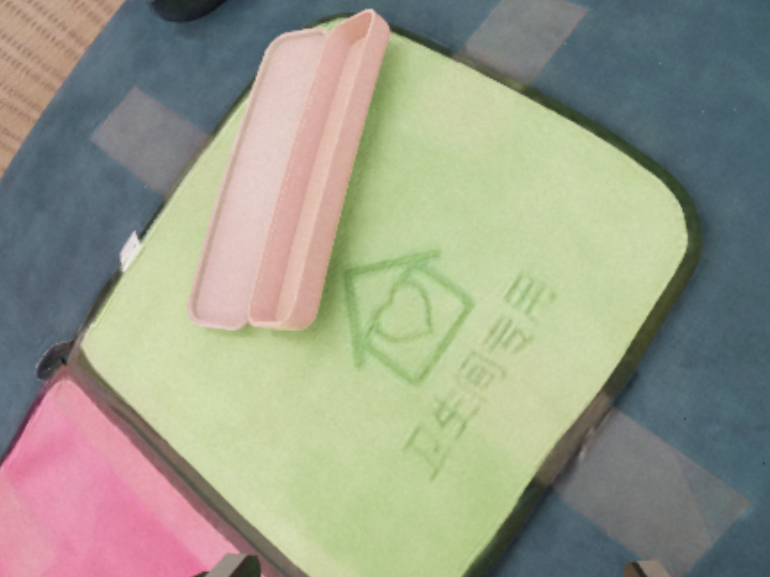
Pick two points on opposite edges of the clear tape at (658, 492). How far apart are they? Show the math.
True size ≈ 5.2 cm
Edges: (617, 539), (679, 452)
Size in the image = √((679 - 617)² + (539 - 452)²) = 107 px
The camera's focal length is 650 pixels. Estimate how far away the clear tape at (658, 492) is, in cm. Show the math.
Distance = focal length · true size / size in the image = 650 · 5.2 / 107 = 31.6 cm
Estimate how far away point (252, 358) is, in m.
0.350
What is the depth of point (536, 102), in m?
0.341
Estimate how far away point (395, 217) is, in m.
0.346
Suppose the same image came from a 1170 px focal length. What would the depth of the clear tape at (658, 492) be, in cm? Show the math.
Distance = focal length · true size / size in the image = 1170 · 5.2 / 107 = 56.9 cm
